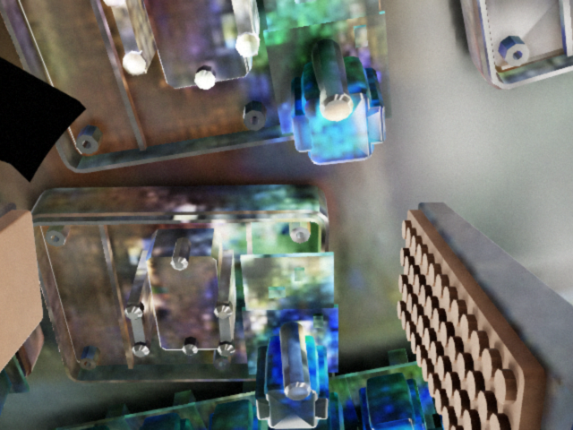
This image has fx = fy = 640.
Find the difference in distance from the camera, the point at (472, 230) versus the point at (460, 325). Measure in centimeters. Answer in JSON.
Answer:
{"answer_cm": 2.0}
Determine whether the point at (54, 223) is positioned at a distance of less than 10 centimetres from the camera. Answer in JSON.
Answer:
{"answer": false}
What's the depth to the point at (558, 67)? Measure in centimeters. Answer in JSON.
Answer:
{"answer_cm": 16.9}
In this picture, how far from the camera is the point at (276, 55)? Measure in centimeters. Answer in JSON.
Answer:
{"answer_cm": 16.0}
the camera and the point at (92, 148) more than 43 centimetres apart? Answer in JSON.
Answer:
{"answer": false}
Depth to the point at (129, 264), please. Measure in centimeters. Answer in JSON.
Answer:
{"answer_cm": 21.2}
